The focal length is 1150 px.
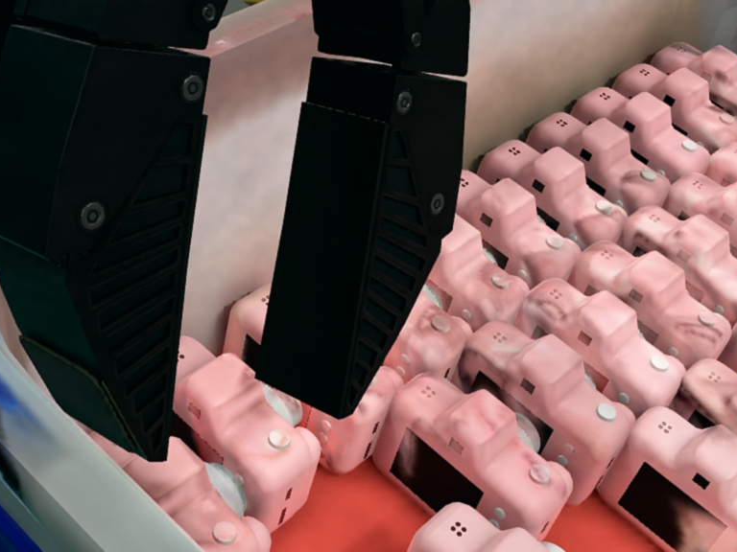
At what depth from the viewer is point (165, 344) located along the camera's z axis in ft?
0.669

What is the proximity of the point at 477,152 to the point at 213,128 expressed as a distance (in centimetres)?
22.0

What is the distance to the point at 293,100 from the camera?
468mm

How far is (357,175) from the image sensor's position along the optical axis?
0.785ft

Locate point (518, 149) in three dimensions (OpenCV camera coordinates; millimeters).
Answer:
(80, -68, 615)

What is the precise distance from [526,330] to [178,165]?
36.7 centimetres

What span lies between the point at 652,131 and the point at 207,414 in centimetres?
32.9

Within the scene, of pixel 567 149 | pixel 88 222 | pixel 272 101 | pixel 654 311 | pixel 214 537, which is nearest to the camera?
pixel 88 222

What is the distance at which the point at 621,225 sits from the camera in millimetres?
596

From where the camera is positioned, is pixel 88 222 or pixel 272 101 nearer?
pixel 88 222

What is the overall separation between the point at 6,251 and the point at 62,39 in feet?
0.126

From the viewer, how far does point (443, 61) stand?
24.2cm

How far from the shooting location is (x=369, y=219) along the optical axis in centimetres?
23.8

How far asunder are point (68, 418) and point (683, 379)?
313mm

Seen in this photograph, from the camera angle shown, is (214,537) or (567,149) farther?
(567,149)

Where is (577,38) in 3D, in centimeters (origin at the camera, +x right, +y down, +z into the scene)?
(11.7, -13.3, 64.6)

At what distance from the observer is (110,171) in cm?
18.6

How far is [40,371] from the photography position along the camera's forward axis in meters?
0.215

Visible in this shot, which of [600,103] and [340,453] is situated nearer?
[340,453]

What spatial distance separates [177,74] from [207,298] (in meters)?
0.310

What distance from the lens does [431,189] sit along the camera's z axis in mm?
251

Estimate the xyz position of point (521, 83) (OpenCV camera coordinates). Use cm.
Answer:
(8.3, -10.4, 62.1)

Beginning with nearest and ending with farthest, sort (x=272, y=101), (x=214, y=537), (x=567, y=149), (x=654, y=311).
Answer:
(x=214, y=537) < (x=272, y=101) < (x=654, y=311) < (x=567, y=149)
